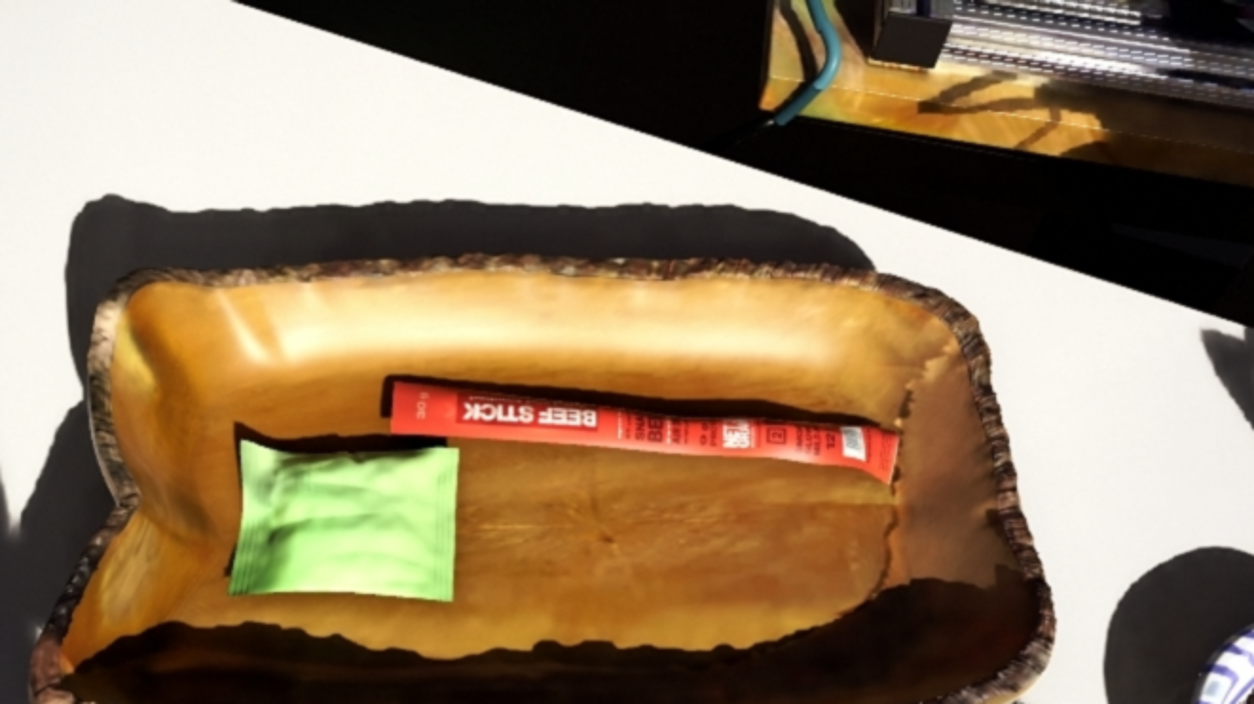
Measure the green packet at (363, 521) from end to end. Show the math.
Real span ~ 9.9 cm
Opposite edges: (243, 518), (454, 525)
Apparent span = sqrt((454 - 243)**2 + (525 - 518)**2) = 211 px
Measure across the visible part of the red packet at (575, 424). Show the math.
Real span ~ 24.6 cm
Opposite edges: (392, 406), (895, 456)
Apparent span = sqrt((895 - 392)**2 + (456 - 406)**2) = 505 px
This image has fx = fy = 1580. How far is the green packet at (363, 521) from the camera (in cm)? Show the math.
Distance = focal length * real span / apparent span = 1580 * 9.9 / 211 = 74.1 cm
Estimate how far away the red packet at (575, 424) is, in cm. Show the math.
Distance = focal length * real span / apparent span = 1580 * 24.6 / 505 = 77.0 cm
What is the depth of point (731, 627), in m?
0.73
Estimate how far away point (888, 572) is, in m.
0.75
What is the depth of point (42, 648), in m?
0.64
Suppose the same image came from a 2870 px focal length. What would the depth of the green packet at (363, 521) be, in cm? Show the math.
Distance = focal length * real span / apparent span = 2870 * 9.9 / 211 = 134.7 cm
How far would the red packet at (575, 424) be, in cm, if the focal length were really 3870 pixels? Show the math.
Distance = focal length * real span / apparent span = 3870 * 24.6 / 505 = 188.5 cm
